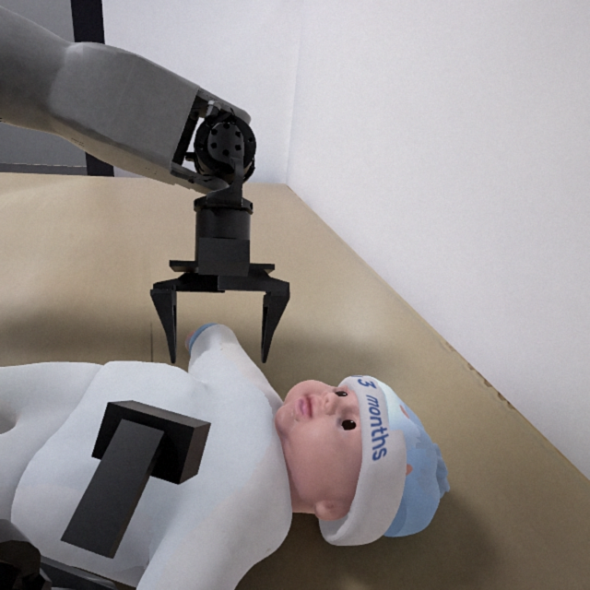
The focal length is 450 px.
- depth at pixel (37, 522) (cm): 27
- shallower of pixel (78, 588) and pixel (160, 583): pixel (78, 588)
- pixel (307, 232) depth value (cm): 100
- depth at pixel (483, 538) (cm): 37
